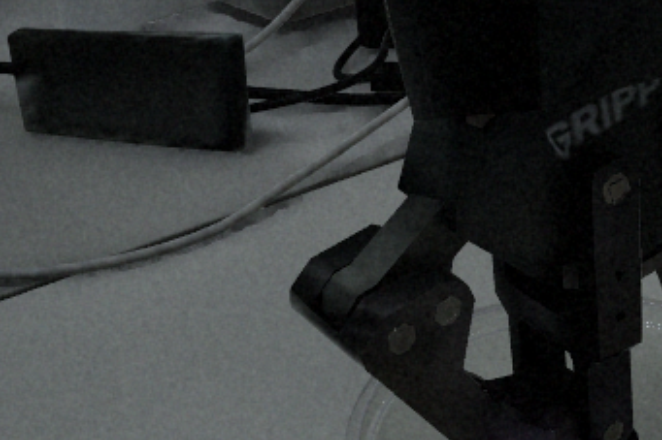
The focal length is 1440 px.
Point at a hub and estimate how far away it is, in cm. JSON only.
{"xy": [185, 94], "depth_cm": 64.4}
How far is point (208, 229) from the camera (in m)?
0.575
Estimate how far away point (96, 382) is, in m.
0.488
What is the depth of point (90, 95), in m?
0.661
